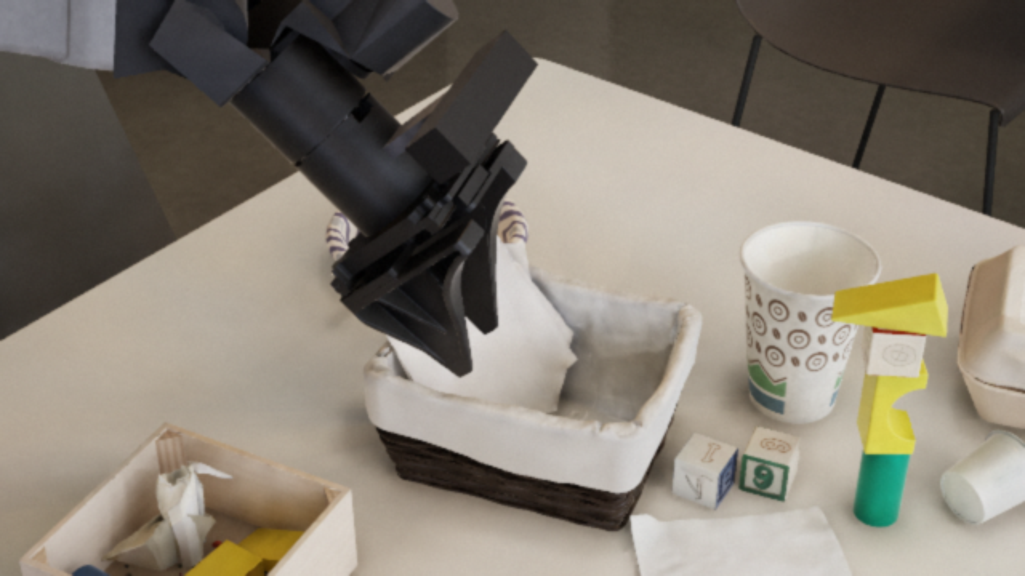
Input: length the yellow block located at [921, 303] please
Tell me briefly.
Output: Looks like 2.4 inches.
Input: Measure the straight-line distance from the crumpled white paper located at [175, 525] to the yellow block located at [921, 303]. Tell me briefly.
Output: Around 17.4 inches.
